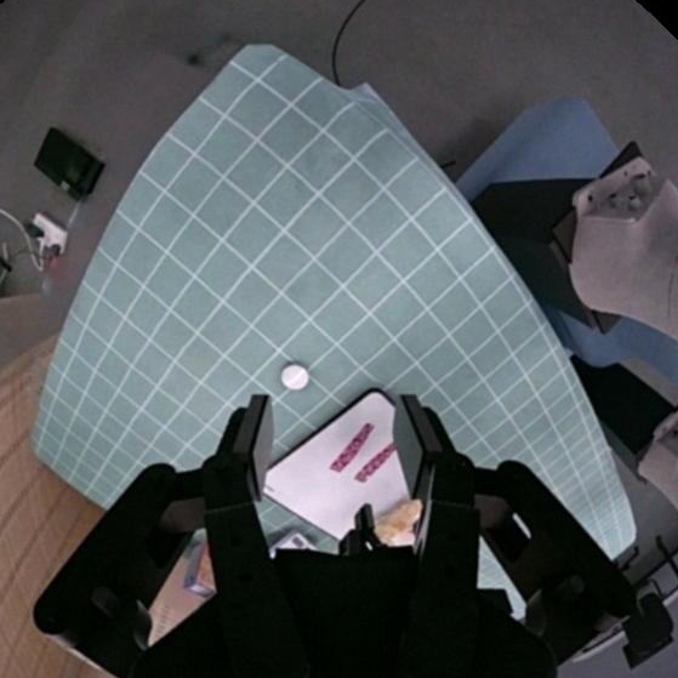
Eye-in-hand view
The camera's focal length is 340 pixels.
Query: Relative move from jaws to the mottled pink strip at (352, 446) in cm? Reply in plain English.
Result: Head 3.4 cm to the right, 19.0 cm down and 21.2 cm forward.
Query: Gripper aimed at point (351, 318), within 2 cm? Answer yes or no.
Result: no
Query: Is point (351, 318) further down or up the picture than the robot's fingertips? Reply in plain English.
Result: In the picture, point (351, 318) appears further up.
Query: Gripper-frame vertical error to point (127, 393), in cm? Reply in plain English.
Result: For the arm to point straight at point (127, 393), its up/down shift in the end effector's frame is 12.3 cm down.
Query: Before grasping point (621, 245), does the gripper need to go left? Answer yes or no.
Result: no
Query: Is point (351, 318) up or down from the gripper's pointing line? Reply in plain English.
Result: In the gripper's frame, the vertical direction toward point (351, 318) is down.
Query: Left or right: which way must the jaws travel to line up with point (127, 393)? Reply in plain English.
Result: Easy: left.
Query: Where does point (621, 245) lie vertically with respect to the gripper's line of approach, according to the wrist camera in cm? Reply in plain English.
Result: Should be 8.7 cm up.
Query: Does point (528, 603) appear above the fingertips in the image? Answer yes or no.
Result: No.
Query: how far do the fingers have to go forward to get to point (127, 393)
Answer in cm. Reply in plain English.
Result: 22.3 cm in the pointing direction.
